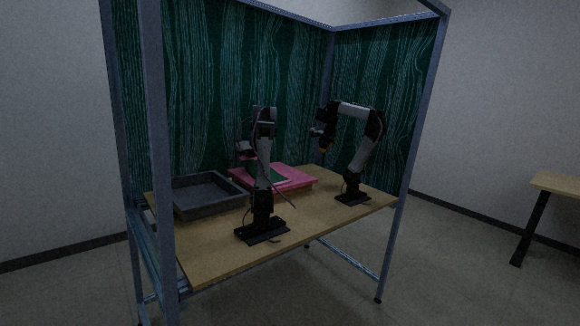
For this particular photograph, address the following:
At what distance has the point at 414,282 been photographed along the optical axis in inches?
69.79

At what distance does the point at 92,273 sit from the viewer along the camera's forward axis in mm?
1605

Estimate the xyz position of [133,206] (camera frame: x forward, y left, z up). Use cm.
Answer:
(110.2, 70.5, -19.8)

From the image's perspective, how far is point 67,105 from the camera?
5.018 feet

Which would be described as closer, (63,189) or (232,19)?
(232,19)

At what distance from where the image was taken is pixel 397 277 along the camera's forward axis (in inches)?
71.31

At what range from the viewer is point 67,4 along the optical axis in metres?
1.411

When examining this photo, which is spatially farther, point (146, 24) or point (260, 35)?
point (260, 35)

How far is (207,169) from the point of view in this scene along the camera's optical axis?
4.320 ft

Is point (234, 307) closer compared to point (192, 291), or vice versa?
point (192, 291)

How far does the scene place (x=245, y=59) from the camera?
50.17 inches

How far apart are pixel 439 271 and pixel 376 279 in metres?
0.724

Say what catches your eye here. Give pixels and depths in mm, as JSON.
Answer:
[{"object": "tub", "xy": [212, 190], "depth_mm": 1213}, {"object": "board", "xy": [301, 179], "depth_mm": 1276}]

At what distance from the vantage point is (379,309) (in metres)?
1.528

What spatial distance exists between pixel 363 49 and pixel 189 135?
3.626ft

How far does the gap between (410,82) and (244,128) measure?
924mm

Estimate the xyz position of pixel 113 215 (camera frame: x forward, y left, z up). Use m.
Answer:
(1.863, 1.344, -0.397)

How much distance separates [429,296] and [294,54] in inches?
71.66
